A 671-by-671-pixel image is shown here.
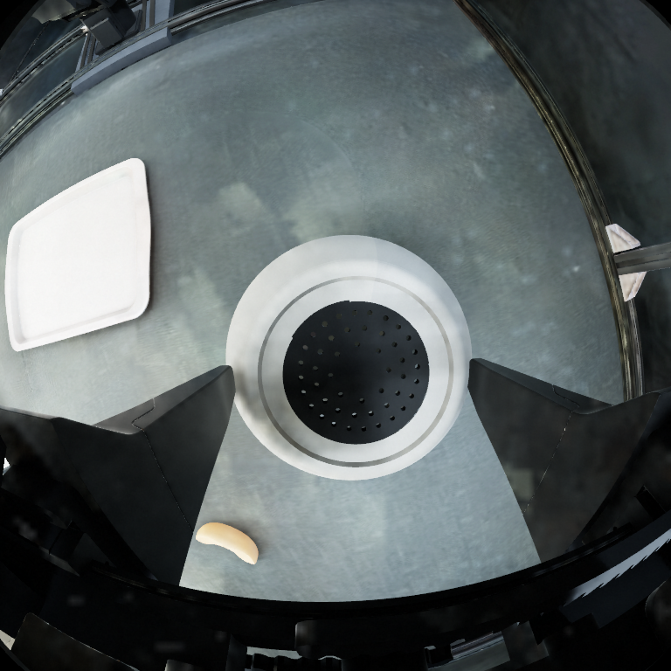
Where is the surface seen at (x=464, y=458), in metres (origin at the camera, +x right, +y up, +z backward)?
(0.109, -0.103, -0.237)

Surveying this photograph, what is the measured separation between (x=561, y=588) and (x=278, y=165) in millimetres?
274

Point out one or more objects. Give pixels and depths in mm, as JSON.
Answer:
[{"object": "white tray", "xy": [90, 254], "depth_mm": 225}]

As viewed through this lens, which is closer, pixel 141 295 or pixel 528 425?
pixel 528 425

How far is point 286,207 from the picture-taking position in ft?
0.748

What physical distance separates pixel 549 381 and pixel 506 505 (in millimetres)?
124

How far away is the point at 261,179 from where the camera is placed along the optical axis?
22.7 cm

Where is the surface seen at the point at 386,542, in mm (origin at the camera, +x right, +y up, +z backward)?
(46, -186, -239)

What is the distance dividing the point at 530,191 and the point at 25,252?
1.731 feet

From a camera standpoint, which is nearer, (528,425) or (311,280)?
(528,425)

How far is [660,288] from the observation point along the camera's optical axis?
0.186m

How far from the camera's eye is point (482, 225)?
0.230 meters

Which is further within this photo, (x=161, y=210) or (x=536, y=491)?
(x=161, y=210)

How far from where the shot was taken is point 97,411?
0.231 metres

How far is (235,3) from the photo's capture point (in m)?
0.204

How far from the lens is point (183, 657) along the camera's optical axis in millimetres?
22

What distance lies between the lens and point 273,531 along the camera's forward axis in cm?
23.7

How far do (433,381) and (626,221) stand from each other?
1.023 feet
